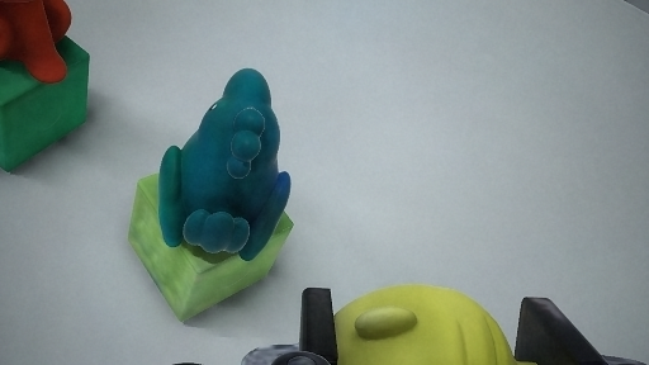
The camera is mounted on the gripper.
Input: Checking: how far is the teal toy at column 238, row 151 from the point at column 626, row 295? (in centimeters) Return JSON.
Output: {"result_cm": 31.1}
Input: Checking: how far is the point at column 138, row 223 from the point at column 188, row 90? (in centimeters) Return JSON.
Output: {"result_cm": 12.1}
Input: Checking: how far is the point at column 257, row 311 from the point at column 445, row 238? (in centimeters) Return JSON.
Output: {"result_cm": 13.4}
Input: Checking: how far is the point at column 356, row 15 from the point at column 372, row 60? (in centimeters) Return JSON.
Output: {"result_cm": 4.8}
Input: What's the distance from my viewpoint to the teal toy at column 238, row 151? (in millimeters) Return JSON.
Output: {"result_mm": 244}
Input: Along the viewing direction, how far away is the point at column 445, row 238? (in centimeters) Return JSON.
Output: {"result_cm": 41.1}
